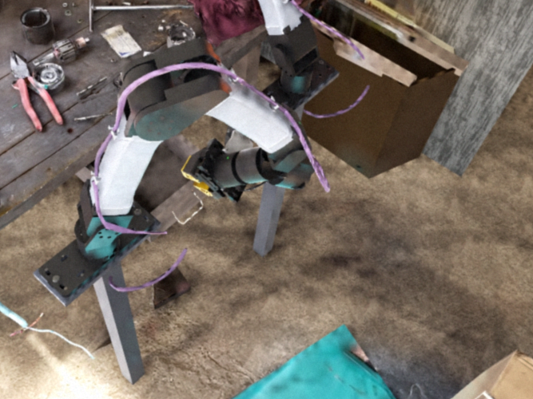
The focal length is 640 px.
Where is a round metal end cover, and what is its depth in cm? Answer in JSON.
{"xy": [50, 71], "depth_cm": 126.0}
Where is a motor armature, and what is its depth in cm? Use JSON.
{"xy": [62, 49], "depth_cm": 128.2}
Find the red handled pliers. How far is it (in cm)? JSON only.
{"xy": [21, 69], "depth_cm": 127.1}
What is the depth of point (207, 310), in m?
1.841
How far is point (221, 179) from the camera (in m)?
1.072
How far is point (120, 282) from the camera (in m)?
1.208
